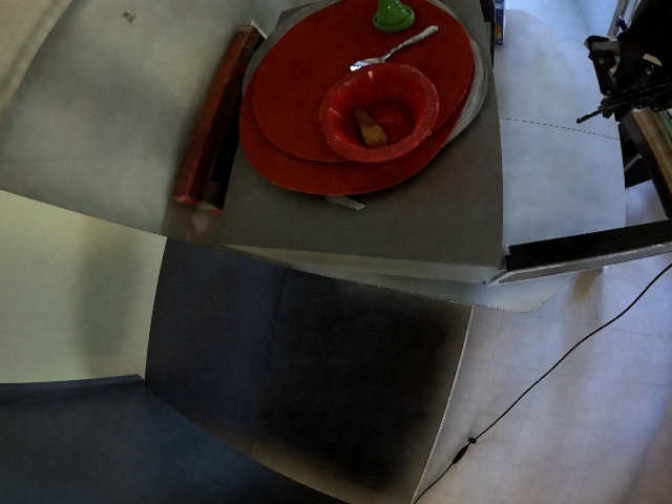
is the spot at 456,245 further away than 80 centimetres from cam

no

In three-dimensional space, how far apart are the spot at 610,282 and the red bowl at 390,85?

137.4 centimetres

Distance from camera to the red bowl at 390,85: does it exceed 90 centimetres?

no

